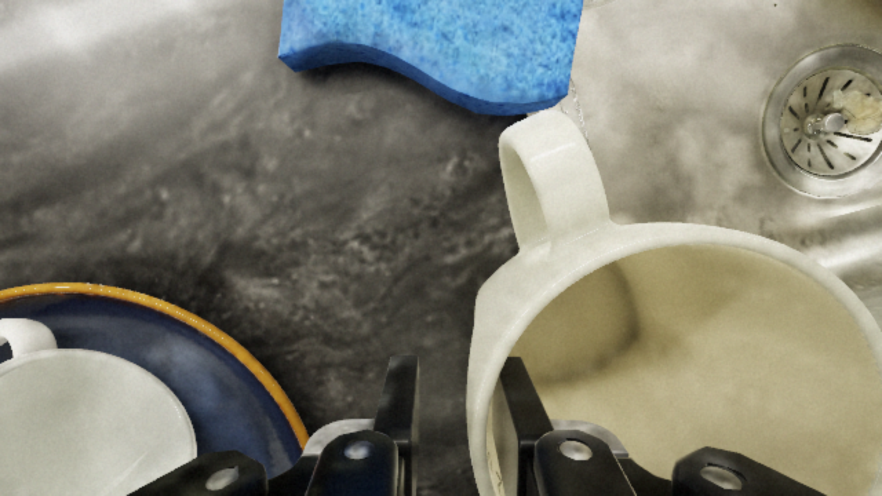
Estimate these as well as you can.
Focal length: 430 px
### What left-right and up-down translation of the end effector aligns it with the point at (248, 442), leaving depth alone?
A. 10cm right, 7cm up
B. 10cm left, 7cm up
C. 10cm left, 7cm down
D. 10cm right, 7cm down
C

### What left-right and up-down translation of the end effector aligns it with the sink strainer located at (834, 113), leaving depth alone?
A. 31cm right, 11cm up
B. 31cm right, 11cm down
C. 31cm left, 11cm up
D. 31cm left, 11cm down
A

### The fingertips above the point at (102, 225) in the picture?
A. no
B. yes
A

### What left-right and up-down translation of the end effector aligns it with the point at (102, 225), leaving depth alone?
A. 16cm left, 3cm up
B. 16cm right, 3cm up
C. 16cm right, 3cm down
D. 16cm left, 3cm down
A

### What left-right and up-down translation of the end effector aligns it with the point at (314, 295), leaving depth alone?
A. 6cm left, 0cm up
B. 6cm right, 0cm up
A

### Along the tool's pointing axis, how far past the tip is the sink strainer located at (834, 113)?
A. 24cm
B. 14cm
A

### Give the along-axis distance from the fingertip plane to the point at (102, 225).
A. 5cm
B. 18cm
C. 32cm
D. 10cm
D

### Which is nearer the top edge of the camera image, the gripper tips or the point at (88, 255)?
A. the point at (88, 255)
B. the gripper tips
A

